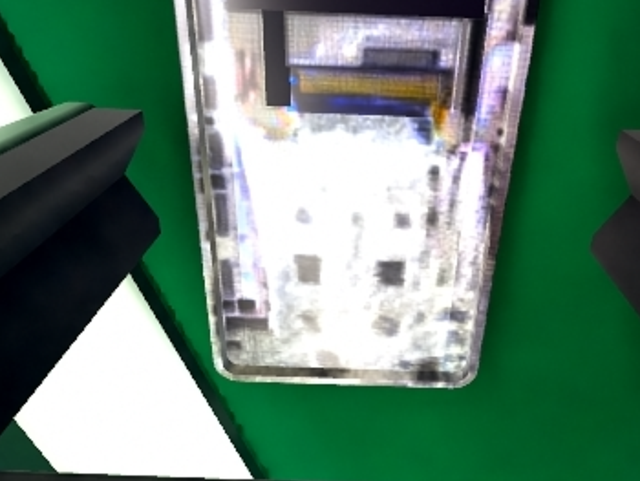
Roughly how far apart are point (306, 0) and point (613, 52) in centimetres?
5.6

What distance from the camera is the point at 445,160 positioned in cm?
9.8

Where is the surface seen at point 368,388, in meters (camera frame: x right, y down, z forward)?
(0.012, 0.037, 0.133)

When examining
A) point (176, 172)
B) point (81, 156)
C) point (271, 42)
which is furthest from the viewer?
point (176, 172)

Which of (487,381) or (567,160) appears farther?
(487,381)

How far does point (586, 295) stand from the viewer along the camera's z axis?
117mm

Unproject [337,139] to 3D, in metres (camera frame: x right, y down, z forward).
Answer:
(0.003, -0.018, 0.098)

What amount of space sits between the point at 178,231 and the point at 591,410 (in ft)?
0.359

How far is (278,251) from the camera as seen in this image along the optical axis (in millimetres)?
109

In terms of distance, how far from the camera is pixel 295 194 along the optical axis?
0.103 metres

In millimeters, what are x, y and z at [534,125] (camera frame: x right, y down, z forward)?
(41, -22, 101)

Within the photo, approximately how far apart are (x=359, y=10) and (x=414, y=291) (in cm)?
5.5

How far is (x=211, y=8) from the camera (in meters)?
0.090

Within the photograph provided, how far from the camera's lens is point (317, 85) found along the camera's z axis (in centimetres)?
9.3

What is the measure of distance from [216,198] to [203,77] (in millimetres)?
22

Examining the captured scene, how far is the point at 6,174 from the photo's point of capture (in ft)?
0.197

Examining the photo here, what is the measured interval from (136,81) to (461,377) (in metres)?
0.090

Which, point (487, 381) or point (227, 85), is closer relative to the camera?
point (227, 85)

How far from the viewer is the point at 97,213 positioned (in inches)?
3.19

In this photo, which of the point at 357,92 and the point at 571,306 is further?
the point at 571,306

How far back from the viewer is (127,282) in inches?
4.67

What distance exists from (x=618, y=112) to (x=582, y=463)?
0.095 meters

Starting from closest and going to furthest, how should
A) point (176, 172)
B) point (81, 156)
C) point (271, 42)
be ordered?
point (81, 156) → point (271, 42) → point (176, 172)
